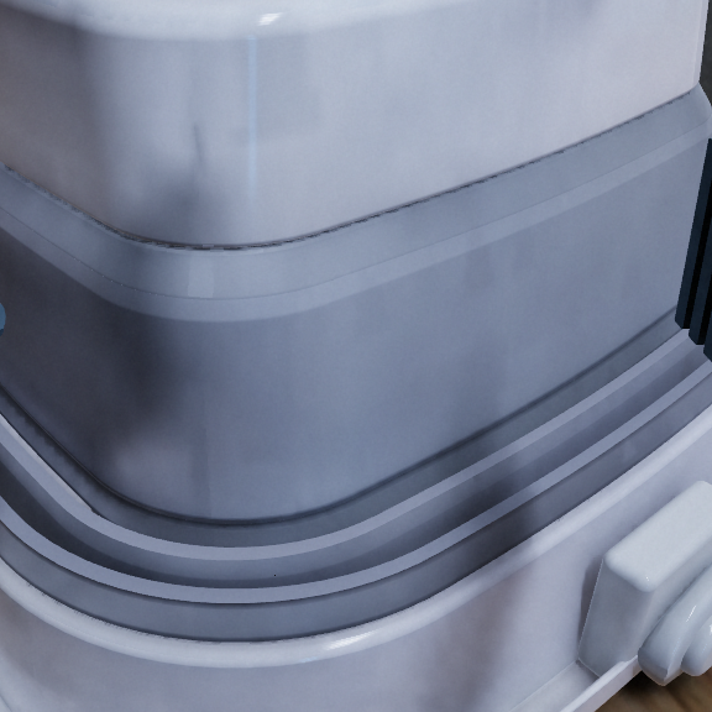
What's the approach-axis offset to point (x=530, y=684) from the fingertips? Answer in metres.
around 0.007 metres

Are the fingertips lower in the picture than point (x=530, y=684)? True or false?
false

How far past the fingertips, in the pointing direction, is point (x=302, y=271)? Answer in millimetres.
around 8 millimetres

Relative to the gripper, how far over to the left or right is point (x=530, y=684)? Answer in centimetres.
3.9 centimetres right

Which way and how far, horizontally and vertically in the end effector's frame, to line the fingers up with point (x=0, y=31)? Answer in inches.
2.1 inches left, then 0.7 inches up

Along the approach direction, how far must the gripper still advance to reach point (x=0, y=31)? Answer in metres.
around 0.033 metres

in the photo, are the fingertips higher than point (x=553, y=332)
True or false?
true

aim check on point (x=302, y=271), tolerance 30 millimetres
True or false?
true

